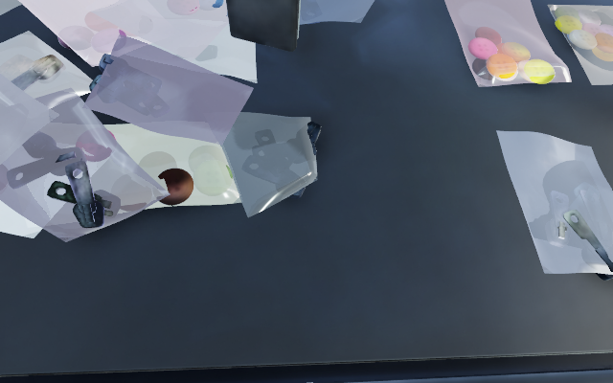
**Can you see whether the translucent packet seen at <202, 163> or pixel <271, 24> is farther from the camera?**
translucent packet seen at <202, 163>

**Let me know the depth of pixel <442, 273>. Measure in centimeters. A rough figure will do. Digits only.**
16

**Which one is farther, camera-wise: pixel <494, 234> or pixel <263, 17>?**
pixel <494, 234>

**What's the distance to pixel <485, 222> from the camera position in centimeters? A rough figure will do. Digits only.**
18

